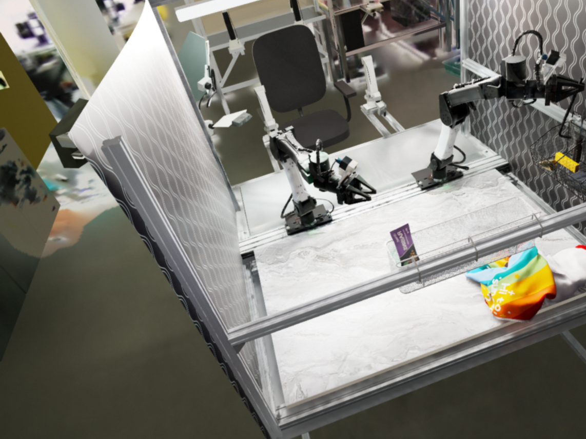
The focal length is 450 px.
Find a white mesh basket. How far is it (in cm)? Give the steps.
Position in the image: (392, 267)
Edges: (390, 269), (540, 216)
Size in pixels = √((540 - 390)² + (269 - 216)²) = 159 px
Actual size ≈ 38.8 cm
Distance = focal length × actual size / size in pixels = 450 × 38.8 / 159 = 109.8 cm
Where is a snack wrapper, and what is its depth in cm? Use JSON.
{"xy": [401, 243], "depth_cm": 113.9}
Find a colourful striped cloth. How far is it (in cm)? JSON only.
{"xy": [525, 284], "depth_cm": 133.8}
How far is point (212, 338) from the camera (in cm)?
99.9
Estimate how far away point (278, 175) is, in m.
2.234
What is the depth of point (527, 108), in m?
1.683
